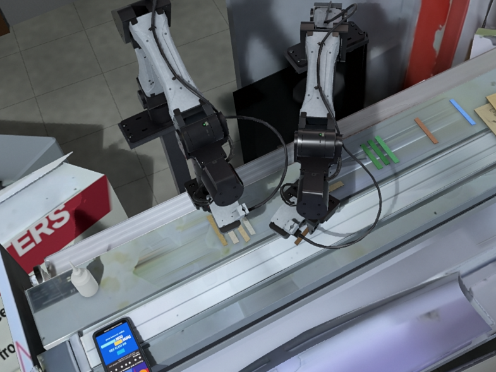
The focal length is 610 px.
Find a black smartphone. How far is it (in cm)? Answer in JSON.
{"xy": [127, 354], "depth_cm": 116.1}
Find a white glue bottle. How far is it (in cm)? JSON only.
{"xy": [86, 279], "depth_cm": 120.4}
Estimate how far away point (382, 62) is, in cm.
238.2
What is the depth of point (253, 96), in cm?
219.0
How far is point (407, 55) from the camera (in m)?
2.371
